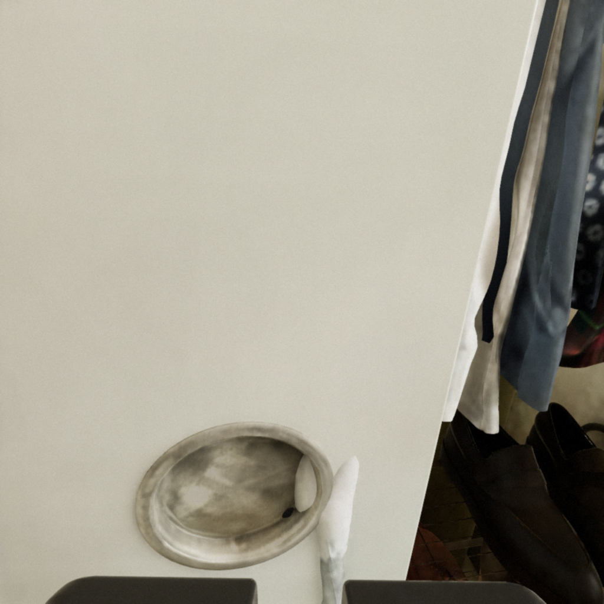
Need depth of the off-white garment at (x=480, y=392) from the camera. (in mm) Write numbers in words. Four hundred eleven millimetres.
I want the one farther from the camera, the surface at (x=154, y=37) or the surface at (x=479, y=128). The surface at (x=479, y=128).
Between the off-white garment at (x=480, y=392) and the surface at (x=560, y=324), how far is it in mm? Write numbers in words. One hundred three millimetres.
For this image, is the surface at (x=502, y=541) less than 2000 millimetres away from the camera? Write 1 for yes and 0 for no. 1
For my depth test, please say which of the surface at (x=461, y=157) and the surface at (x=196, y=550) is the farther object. The surface at (x=196, y=550).
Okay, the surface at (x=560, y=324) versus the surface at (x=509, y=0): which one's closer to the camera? The surface at (x=509, y=0).
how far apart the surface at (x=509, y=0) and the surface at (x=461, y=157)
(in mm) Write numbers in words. Thirty-six millimetres.
